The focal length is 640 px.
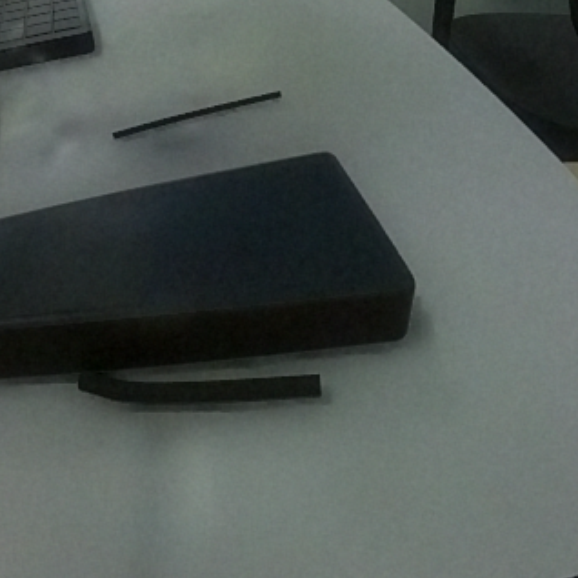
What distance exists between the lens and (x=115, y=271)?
14.4cm

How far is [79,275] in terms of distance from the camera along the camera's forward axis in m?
0.14

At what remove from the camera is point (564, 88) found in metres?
0.81

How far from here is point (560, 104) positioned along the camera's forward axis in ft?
2.55

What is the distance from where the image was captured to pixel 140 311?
13.5cm

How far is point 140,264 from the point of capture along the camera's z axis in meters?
0.15

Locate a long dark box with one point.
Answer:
(298, 257)

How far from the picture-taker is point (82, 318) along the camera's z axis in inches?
5.29

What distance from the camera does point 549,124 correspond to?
29.37 inches
